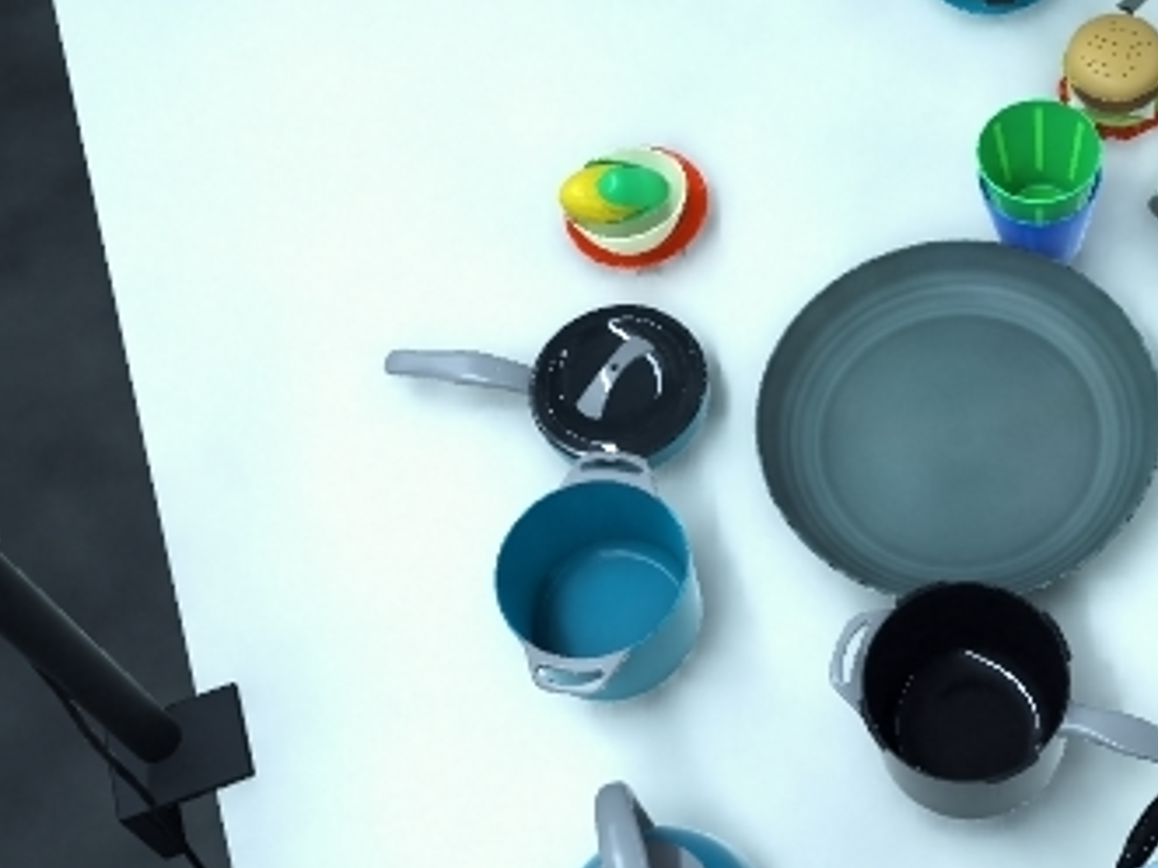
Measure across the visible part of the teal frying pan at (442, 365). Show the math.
Actual span ≈ 9.6 cm
Edge pixels: (388, 355), (531, 377)
Span in pixels = √((531 − 388)² + (377 − 355)²) = 145 px
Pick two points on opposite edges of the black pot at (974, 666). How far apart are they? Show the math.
Actual span ≈ 12.6 cm
Edge pixels: (917, 804), (1066, 639)
Span in pixels = √((1066 − 917)² + (804 − 639)²) = 222 px
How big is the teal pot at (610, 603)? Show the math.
Actual span ≈ 12.9 cm
Edge pixels: (553, 490), (648, 692)
Span in pixels = √((648 − 553)² + (692 − 490)²) = 223 px
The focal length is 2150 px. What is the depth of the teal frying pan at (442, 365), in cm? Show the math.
Distance = focal length × actual span ÷ span in pixels = 2150 × 9.6 ÷ 145 = 142.3 cm
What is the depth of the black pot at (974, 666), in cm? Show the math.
Distance = focal length × actual span ÷ span in pixels = 2150 × 12.6 ÷ 222 = 122.0 cm
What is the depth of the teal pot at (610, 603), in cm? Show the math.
Distance = focal length × actual span ÷ span in pixels = 2150 × 12.9 ÷ 223 = 124.4 cm
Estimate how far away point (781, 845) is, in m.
1.215
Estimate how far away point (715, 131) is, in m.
1.494
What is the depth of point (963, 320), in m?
1.390
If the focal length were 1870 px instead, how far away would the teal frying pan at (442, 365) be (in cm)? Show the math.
Distance = focal length × actual span ÷ span in pixels = 1870 × 9.6 ÷ 145 = 123.8 cm
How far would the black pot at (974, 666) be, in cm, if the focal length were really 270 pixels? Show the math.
Distance = focal length × actual span ÷ span in pixels = 270 × 12.6 ÷ 222 = 15.3 cm
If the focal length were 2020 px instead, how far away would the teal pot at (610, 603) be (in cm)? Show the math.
Distance = focal length × actual span ÷ span in pixels = 2020 × 12.9 ÷ 223 = 116.9 cm
